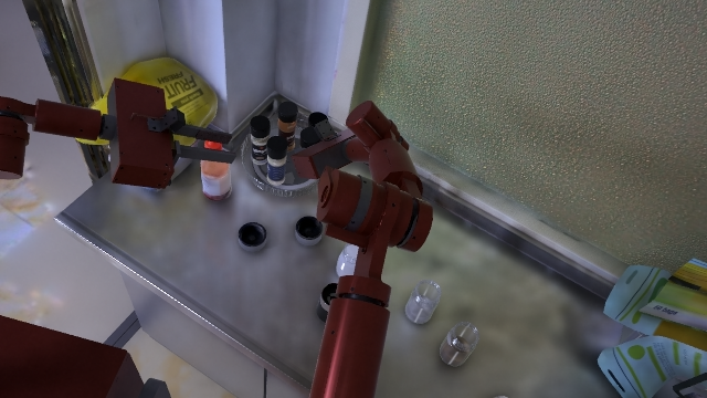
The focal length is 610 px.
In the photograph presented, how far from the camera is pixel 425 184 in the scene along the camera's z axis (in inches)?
50.77

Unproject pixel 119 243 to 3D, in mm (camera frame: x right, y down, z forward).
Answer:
(-444, 85, 1160)

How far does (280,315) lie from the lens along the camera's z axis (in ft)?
3.667

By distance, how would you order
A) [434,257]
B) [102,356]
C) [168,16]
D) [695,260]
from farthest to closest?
1. [434,257]
2. [168,16]
3. [695,260]
4. [102,356]

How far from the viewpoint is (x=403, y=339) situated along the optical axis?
1.121 metres

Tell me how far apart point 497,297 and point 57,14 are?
930 mm

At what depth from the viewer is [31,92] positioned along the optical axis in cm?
230.5

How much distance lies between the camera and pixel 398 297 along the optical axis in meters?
1.169

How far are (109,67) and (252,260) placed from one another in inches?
17.14

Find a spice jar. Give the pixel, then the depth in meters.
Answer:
(280, 178), 1.254 meters

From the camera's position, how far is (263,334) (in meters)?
1.093

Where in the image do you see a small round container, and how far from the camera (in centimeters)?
(310, 231), 121.9 centimeters

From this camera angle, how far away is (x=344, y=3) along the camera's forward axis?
110.1 cm

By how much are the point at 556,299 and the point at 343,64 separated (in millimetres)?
628

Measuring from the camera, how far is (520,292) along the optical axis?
1.210 metres

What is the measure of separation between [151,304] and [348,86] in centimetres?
73.4

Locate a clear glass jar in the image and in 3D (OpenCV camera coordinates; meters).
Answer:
[425,287], at (0.134, 0.165, 1.129)

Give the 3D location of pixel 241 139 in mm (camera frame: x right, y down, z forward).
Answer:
(-242, -128, 1317)

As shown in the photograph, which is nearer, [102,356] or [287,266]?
[102,356]

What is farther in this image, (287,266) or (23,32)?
(23,32)
